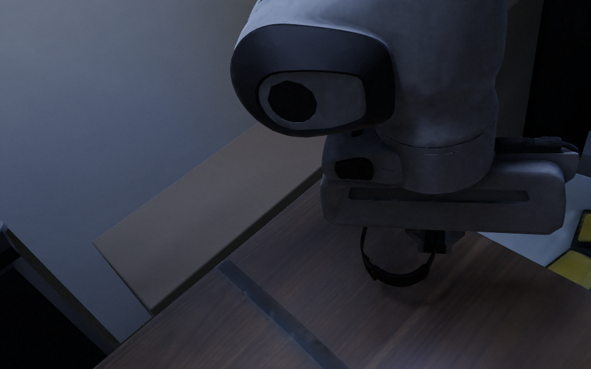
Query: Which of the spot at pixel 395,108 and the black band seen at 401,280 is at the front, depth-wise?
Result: The spot at pixel 395,108
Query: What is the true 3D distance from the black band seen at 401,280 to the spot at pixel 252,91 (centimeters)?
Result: 23.2 centimeters
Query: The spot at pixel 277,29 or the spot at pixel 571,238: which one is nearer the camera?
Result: The spot at pixel 277,29
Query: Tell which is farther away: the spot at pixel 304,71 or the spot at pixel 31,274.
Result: The spot at pixel 31,274
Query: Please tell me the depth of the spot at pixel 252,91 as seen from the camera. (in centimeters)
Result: 29.9 centimeters
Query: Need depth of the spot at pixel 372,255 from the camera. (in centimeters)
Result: 52.0 centimeters
